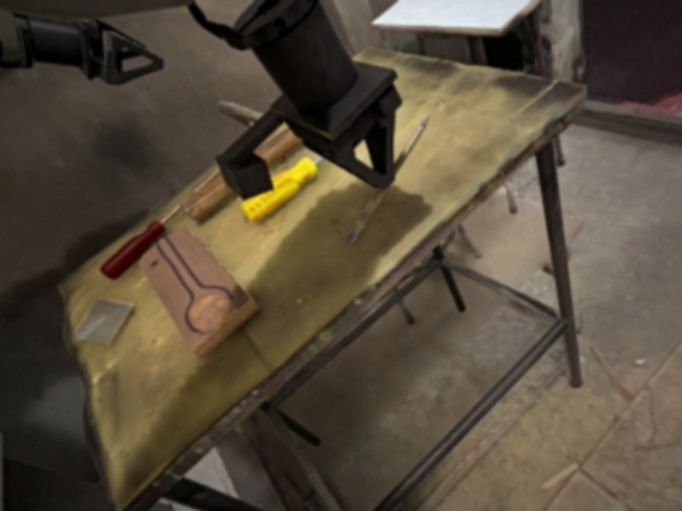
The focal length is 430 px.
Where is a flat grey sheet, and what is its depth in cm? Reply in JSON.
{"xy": [97, 320], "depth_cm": 50.5}
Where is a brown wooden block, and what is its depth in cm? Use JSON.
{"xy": [186, 284], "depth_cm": 47.2}
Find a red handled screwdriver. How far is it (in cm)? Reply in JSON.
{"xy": [144, 238], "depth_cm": 56.6}
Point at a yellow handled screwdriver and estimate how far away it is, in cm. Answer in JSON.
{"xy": [305, 167], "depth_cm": 51.8}
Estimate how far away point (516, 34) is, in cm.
135.2
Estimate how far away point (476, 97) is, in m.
0.514
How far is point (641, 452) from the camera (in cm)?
85.7
